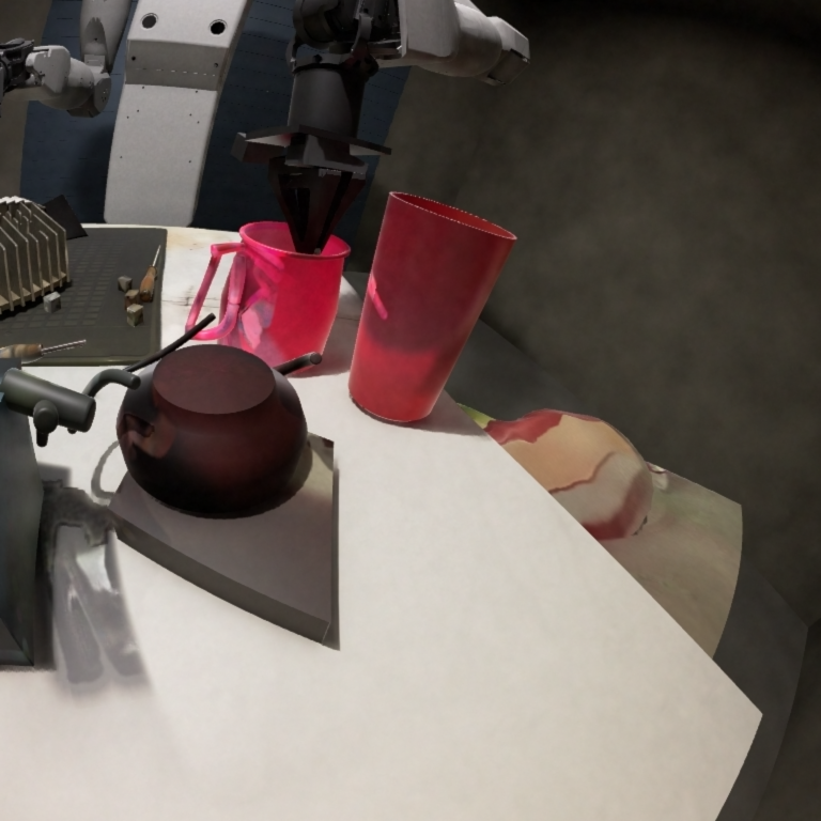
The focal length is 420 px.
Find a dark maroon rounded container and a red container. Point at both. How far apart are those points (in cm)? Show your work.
Dark maroon rounded container: pixel (192, 513), depth: about 17.9 cm
Red container: pixel (426, 257), depth: about 25.3 cm
Gap across the image: about 18.4 cm
Depth gap = 25.3 - 17.9 = 7.4 cm
Straight-line distance = sqrt(gap across the image^2 + depth gap^2) = sqrt(18.4^2 + 7.4^2) = 19.8 cm
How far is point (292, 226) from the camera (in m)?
0.31
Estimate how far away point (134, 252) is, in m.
0.46
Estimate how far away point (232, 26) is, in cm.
43.6
